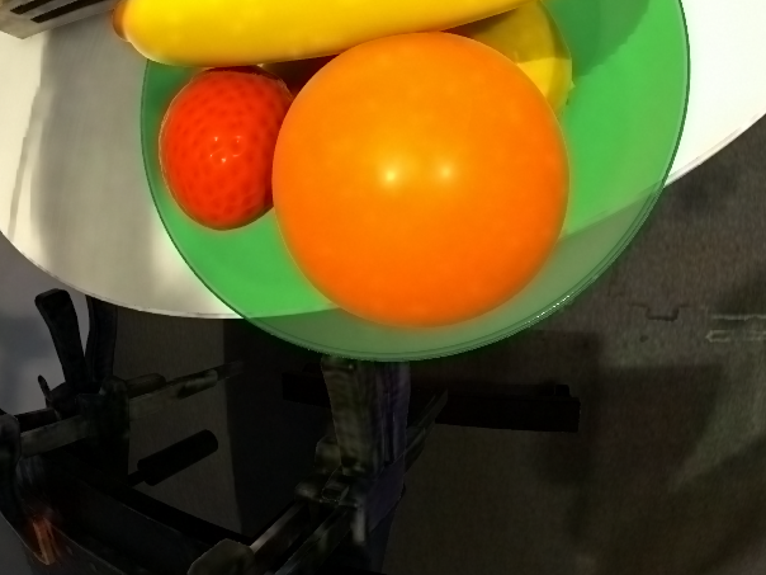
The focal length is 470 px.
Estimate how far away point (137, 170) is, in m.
0.217
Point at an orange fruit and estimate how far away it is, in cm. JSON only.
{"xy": [471, 215], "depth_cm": 8.1}
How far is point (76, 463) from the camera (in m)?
0.196
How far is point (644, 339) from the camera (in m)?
0.860
